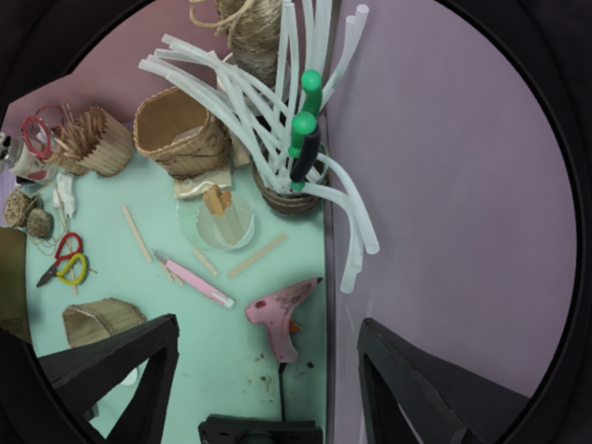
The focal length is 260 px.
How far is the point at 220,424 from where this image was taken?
1.049 feet

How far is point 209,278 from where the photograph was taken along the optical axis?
0.393 meters

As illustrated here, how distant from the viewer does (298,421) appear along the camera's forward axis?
13.63 inches

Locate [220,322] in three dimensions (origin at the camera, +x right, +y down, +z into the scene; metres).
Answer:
(-0.119, 0.158, 0.384)

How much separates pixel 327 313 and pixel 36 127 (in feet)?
2.314

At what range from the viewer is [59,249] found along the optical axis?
1.266 feet

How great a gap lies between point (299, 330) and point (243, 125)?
290 millimetres

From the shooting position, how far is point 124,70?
0.287 metres

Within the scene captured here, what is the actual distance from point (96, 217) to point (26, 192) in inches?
11.94

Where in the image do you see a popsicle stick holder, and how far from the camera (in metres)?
(115, 146), 0.365 metres

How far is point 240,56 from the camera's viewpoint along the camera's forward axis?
8.43 inches

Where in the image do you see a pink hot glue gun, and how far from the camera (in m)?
[282,303], 0.363 m

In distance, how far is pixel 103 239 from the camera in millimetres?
399

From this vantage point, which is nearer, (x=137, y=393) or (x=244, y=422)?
(x=137, y=393)

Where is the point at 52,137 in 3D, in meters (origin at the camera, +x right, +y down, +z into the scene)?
(-0.440, -0.153, 0.316)

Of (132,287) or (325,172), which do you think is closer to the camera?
(325,172)

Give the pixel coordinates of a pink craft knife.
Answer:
(176,266)

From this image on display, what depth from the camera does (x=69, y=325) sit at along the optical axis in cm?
28.3

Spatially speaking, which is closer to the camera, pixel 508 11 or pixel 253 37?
pixel 508 11

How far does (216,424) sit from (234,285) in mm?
237
